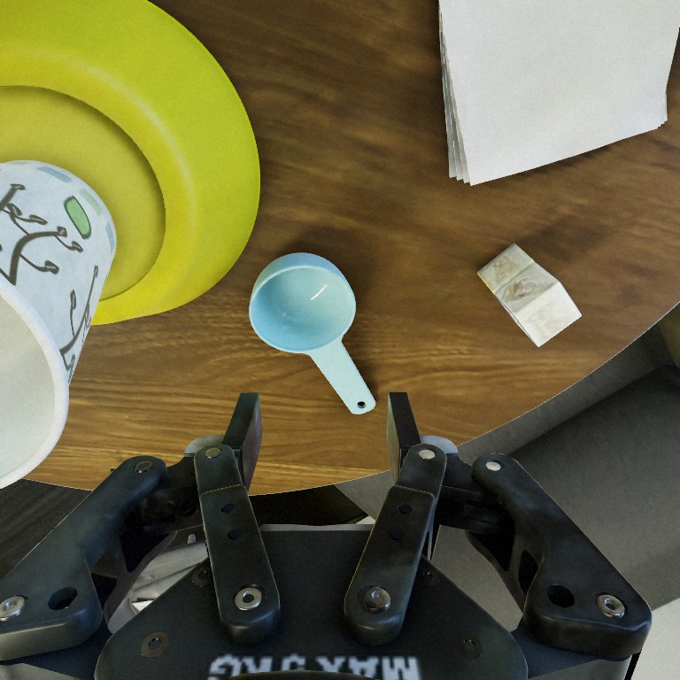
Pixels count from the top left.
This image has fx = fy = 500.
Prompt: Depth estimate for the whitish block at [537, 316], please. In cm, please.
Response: 28.1 cm

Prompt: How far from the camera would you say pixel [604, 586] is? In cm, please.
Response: 10.7 cm

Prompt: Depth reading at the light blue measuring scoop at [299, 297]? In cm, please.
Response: 31.9 cm

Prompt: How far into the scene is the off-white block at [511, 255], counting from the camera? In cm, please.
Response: 31.4 cm

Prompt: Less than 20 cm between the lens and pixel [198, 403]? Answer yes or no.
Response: no

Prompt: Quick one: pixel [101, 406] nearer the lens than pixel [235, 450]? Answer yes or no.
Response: no

